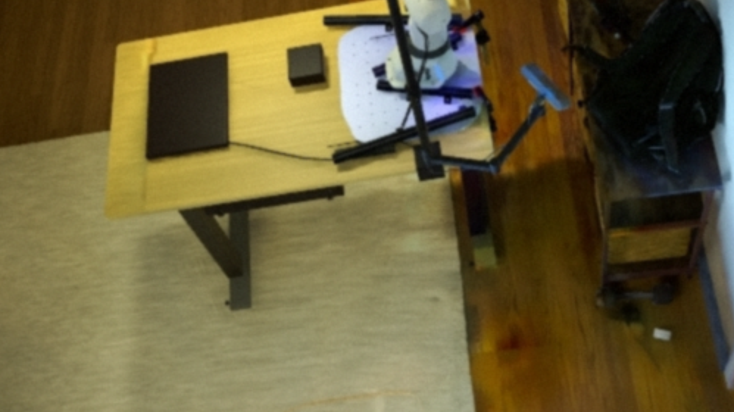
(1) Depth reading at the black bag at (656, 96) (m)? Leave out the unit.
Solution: 2.8
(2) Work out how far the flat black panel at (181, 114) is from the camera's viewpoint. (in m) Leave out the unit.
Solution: 3.1
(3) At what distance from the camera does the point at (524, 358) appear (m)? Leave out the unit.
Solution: 3.4
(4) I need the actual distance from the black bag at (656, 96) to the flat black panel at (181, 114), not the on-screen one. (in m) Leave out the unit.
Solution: 1.5
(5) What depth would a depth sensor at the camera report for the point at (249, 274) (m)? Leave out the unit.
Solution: 3.8
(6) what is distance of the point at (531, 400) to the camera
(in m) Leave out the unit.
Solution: 3.4
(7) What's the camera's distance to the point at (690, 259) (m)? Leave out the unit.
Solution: 3.4
